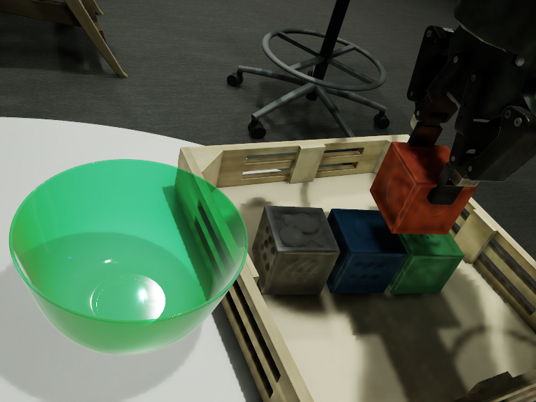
The span of the green bowl from edge to edge is 15.3 cm.
The armchair is at a depth of 184.9 cm.
The estimated distance from the gray block at pixel 309,248 to the armchair at pixel 75,10 is 181.0 cm.
For the swivel chair at pixel 319,89 versus the green bowl, closer to the camera is the green bowl.
